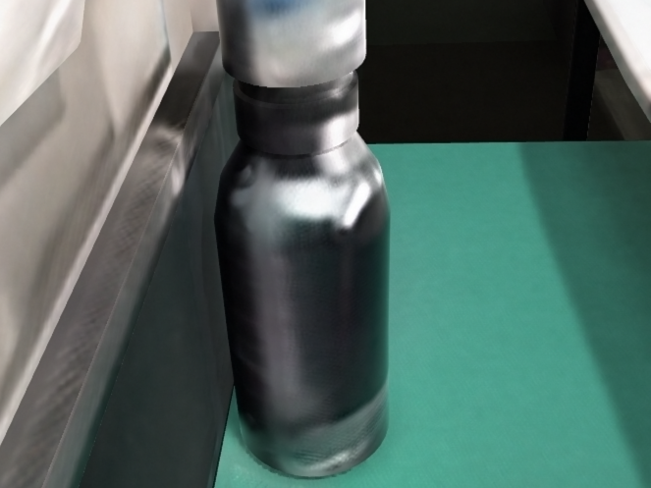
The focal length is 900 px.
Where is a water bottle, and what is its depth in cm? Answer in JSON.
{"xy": [331, 384], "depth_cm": 38.3}
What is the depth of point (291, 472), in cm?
41.5
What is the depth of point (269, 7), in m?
0.301
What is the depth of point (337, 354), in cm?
37.5
